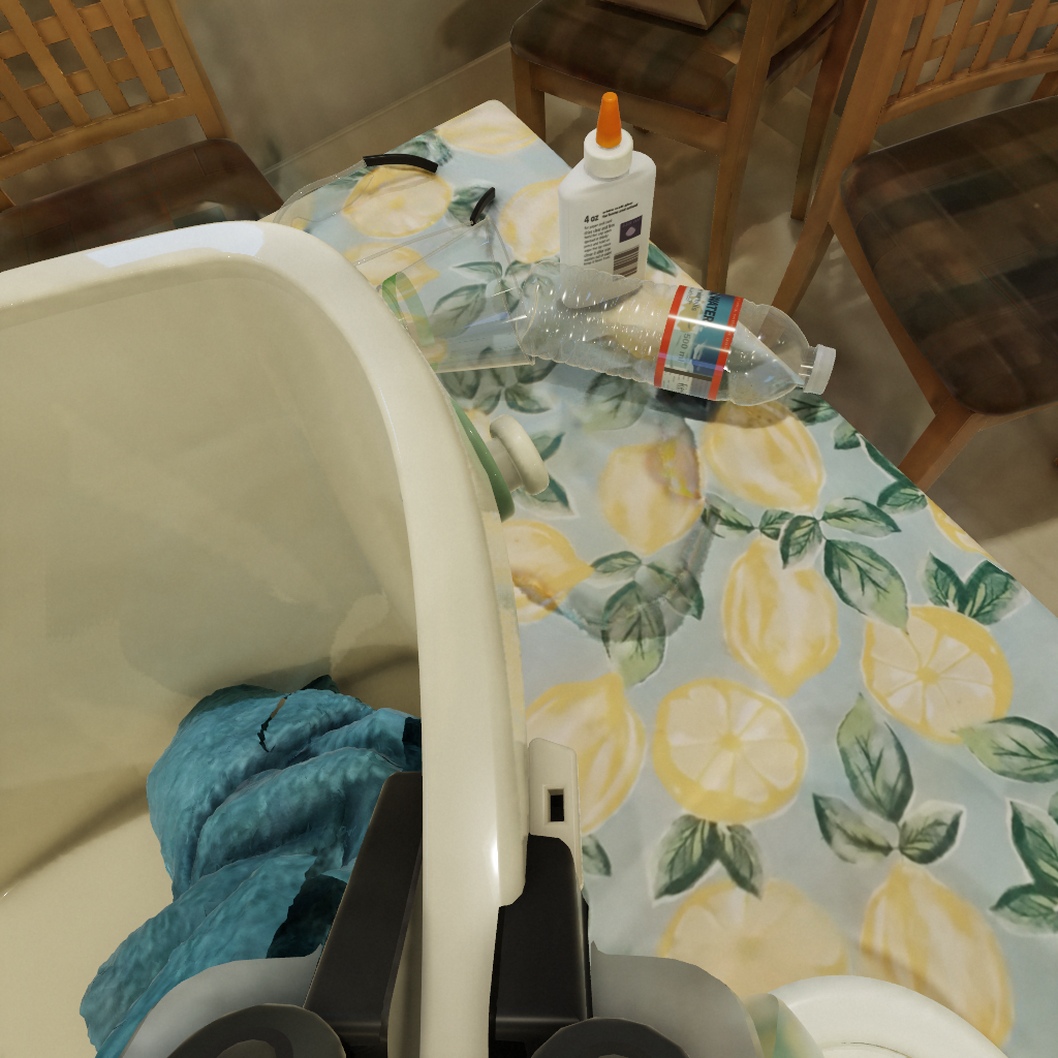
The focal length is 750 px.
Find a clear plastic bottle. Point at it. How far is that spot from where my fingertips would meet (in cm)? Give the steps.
Where the fingertips would meet: pixel (479, 852), depth ≈ 9.0 cm
Clear plastic bottle: pixel (746, 359), depth ≈ 44.3 cm
Forward = object depth − fingertip depth = 44.3 − 9.0 = 35.3 cm
Right of the fingertips ≈ 13.4 cm
Down from the fingertips ≈ -13.9 cm
Total distance = √(forward² + right² + down²) = √(35.3² + 13.4² + (-13.9)²) = 40.2 cm
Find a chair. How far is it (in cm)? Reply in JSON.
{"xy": [983, 241], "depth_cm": 91.2}
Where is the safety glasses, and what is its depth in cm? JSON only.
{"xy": [314, 209], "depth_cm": 57.8}
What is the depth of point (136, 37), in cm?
98.1
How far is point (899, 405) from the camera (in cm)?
134.9
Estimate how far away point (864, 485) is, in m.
0.462
